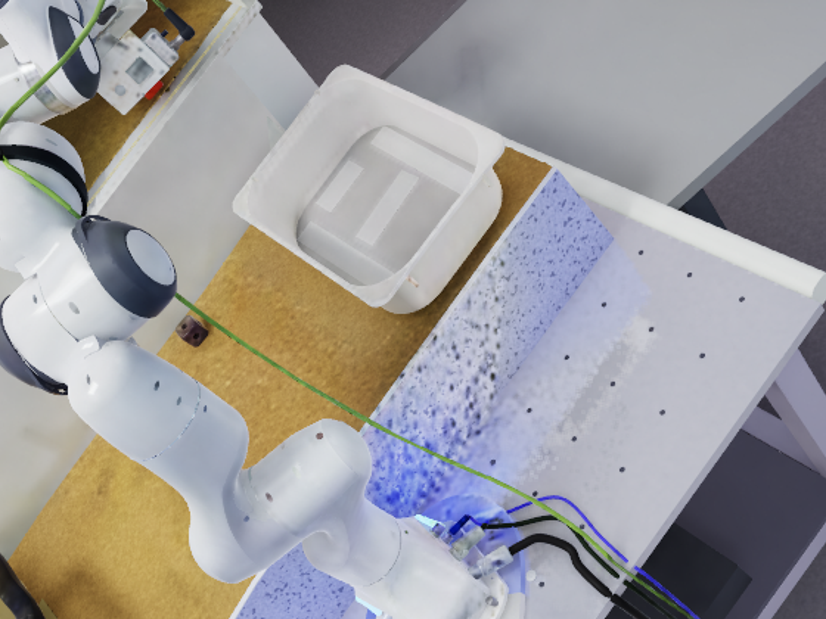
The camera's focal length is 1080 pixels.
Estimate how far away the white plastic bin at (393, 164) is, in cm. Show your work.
Physical size ≈ 31.6 cm
Edges: (321, 271), (436, 104)
Apparent size = √((436 − 321)² + (271 − 104)²) = 203 px
Depth = focal length × physical size ÷ apparent size = 1080 × 31.6 ÷ 203 = 168.1 cm
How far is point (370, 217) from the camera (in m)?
1.672
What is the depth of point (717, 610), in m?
1.919
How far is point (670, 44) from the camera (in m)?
1.769
